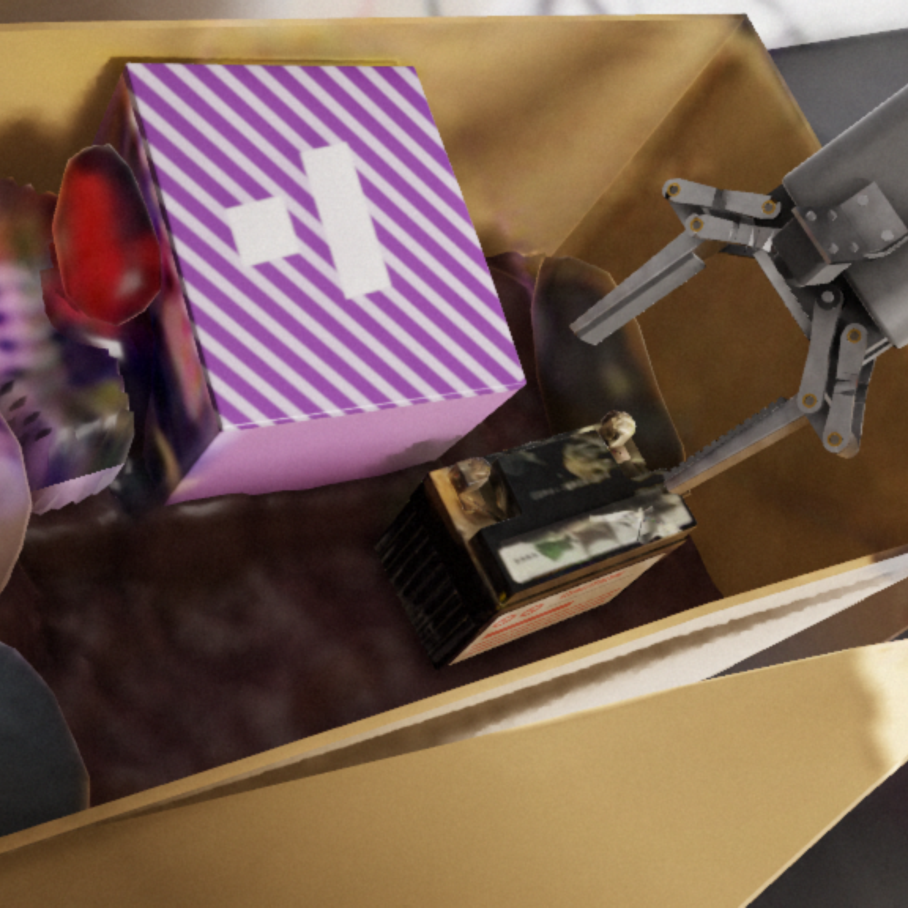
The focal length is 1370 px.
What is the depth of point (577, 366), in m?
0.73
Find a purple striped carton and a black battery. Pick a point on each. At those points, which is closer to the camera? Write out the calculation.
Purple striped carton: at (265, 344), depth ≈ 54.3 cm
Black battery: at (484, 576), depth ≈ 60.3 cm
Compare the depths: 54.3 < 60.3
Closer to the camera: purple striped carton
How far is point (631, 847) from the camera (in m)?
0.46
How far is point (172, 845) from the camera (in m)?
0.39
